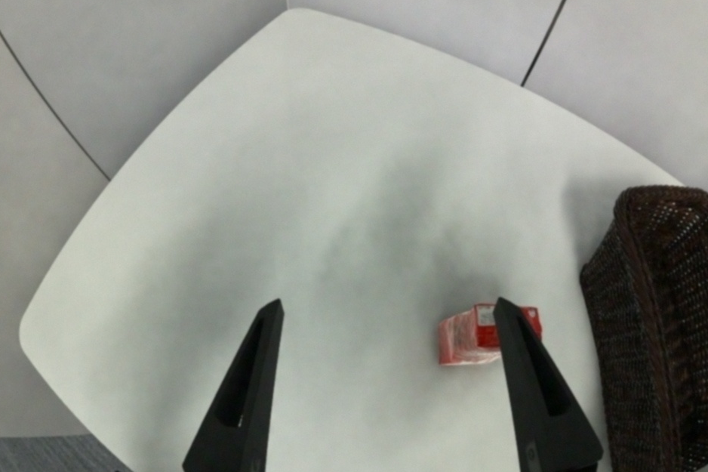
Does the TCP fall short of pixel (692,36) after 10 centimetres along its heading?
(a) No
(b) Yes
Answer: (b) Yes
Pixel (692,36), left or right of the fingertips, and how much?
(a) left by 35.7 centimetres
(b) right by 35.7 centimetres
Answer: (b) right by 35.7 centimetres
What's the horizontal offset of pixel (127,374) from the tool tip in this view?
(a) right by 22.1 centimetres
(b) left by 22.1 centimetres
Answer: (b) left by 22.1 centimetres
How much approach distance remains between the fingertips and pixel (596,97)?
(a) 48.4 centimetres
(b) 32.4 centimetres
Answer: (b) 32.4 centimetres
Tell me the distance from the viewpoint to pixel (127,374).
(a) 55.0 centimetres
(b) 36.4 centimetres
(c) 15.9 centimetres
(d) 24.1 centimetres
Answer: (d) 24.1 centimetres
